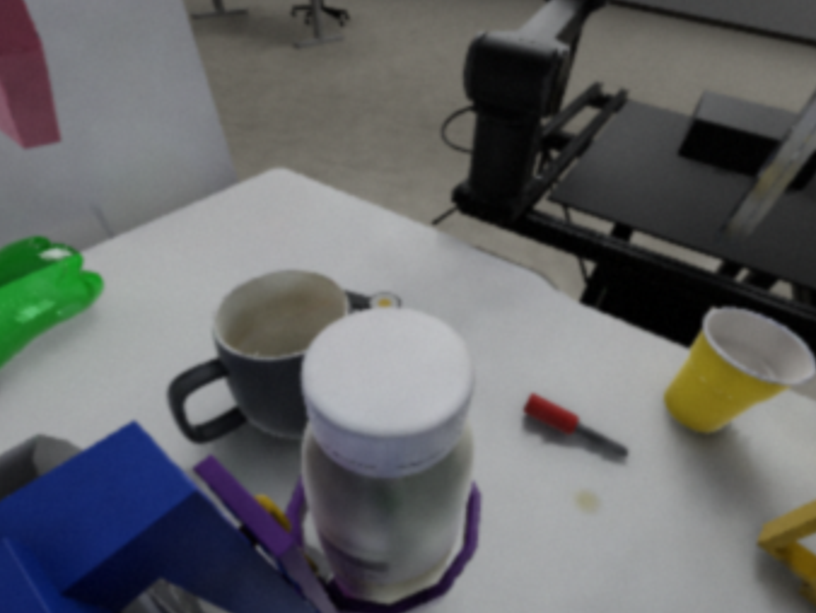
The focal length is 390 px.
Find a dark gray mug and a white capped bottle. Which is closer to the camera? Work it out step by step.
Dark gray mug: at (269, 368), depth ~ 21.4 cm
White capped bottle: at (356, 370), depth ~ 8.6 cm
Depths: 8.6 < 21.4
Answer: white capped bottle
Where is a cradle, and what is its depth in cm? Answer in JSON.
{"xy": [18, 71], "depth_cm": 5.6}
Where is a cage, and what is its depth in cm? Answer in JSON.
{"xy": [295, 563], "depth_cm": 7.5}
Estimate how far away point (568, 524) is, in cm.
25.9
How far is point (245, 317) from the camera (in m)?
0.267
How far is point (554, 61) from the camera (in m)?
0.378
